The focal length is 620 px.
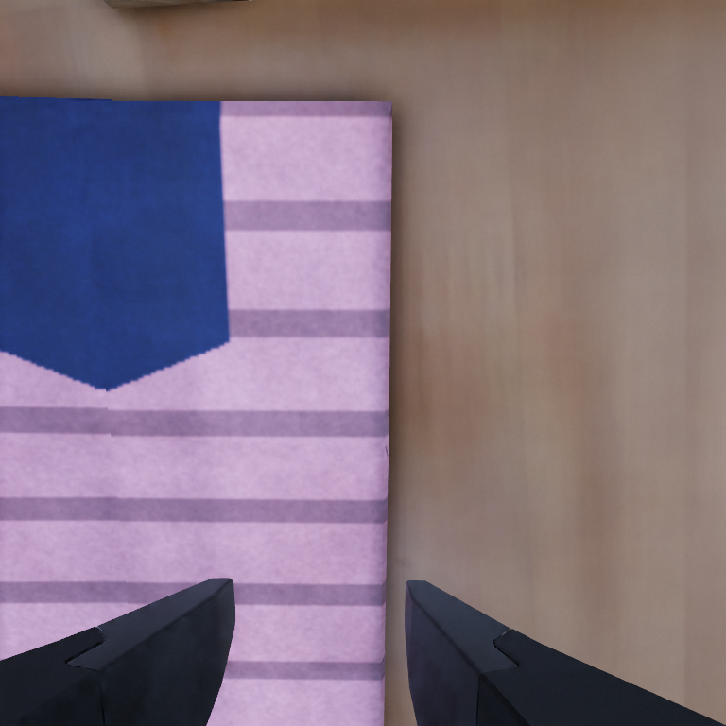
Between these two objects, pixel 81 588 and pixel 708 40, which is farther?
pixel 81 588

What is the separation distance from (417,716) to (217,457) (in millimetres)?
82

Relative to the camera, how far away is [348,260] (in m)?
0.151

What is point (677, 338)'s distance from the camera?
0.164 meters

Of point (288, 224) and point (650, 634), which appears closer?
point (288, 224)

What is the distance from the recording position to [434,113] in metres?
0.152

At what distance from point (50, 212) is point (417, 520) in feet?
0.408

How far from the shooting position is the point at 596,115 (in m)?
0.152

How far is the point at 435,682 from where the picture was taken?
0.301 ft

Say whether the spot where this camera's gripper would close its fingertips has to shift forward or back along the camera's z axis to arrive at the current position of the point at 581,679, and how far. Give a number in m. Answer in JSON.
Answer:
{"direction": "back", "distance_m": 0.055}

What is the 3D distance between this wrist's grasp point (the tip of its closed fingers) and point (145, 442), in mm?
66

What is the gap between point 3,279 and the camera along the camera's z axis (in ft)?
0.498

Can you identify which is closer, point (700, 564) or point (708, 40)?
point (708, 40)

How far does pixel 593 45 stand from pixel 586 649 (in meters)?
0.166

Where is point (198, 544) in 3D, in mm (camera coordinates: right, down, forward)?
(-45, 50, 169)

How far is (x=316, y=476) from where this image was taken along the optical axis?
0.164m

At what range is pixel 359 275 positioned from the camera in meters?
0.151

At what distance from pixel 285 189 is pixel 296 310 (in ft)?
0.095

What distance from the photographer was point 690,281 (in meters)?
0.161

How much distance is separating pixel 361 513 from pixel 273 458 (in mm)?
28

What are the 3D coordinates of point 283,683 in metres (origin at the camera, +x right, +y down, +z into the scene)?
(-0.023, 0.094, 0.181)

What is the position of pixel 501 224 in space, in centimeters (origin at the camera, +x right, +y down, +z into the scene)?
(3.5, -3.5, 15.8)

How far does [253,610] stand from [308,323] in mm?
84

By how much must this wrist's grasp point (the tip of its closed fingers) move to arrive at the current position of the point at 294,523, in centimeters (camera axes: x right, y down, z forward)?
(-1.0, -0.3, 4.3)

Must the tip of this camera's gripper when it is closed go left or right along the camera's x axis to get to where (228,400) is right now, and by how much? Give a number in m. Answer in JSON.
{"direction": "left", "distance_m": 0.026}
